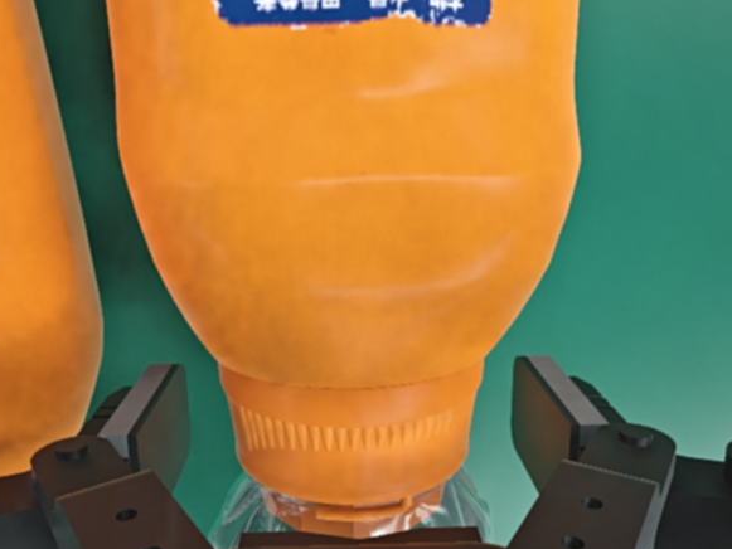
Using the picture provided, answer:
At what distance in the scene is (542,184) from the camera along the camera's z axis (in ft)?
0.363

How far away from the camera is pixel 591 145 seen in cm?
17.5

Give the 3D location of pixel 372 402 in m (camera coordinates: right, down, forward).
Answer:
(0.001, 0.022, 0.120)

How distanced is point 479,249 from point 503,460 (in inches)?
4.17

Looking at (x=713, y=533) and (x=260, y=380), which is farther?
(x=260, y=380)

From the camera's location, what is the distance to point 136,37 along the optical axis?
10.9cm

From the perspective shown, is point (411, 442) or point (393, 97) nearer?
point (393, 97)

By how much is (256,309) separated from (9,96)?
0.061 metres

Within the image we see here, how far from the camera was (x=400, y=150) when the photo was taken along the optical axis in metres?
0.105

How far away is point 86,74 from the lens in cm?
16.4

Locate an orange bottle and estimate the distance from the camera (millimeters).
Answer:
(295, 142), 103 millimeters

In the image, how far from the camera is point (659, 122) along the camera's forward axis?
0.175 metres

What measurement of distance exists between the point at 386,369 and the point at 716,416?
0.125 meters

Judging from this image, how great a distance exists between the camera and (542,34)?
115 millimetres

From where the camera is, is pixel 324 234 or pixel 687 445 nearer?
pixel 324 234

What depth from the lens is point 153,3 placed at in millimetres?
106

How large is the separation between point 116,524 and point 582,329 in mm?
139

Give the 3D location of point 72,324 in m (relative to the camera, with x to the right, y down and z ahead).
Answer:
(-0.058, 0.010, 0.134)
